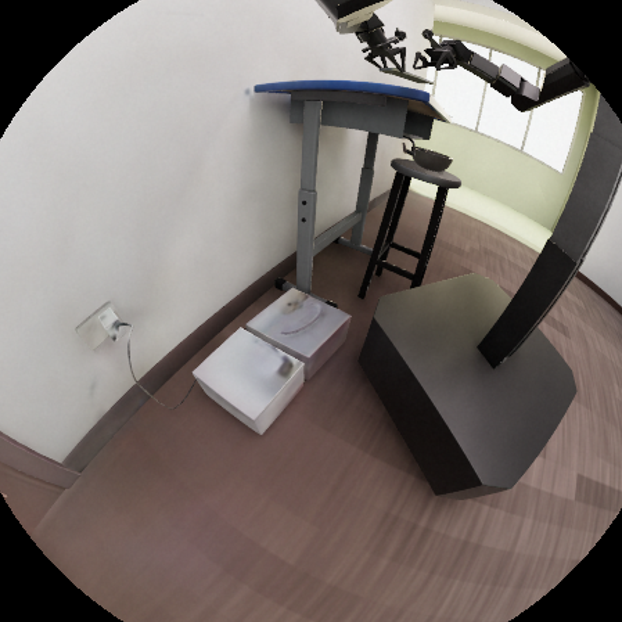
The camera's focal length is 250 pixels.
Operator: Roughly how far is the stool at (x=398, y=164) from the white box at (x=274, y=383) in the actual scene? Reply in plain English.
Robot: Straight-line distance, the stool at (x=398, y=164) to the white box at (x=274, y=383): 733 millimetres.
Operator: Estimate depth: the bowl at (x=432, y=160). Answer in a sentence.
Robot: The bowl at (x=432, y=160) has a depth from the camera of 593 millimetres.
Operator: distance from camera to the stool at (x=398, y=164)? Answer in a sentence.
Robot: The range from the camera to the stool at (x=398, y=164) is 645 millimetres.
Operator: Compute the depth of the wall socket at (x=105, y=322) in camera coordinates. Answer in a sentence.
Robot: The distance from the camera to the wall socket at (x=105, y=322) is 423 millimetres.
Operator: Can you tell how far the white box at (x=274, y=383) is from the camera? Answer in a sentence.
Robot: The camera depth at the white box at (x=274, y=383) is 613 millimetres.
Operator: Find the real distance, not the image one, between the bowl at (x=432, y=160) and the wall socket at (x=105, y=322). Answer in a sentence.
Robot: The wall socket at (x=105, y=322) lies at a distance from the bowl at (x=432, y=160) of about 966 millimetres.
Operator: What is the distance between the camera and pixel (x=119, y=197)? Answer in a sentence.
Robot: The distance from the camera to pixel (x=119, y=197) comes out to 380 millimetres.
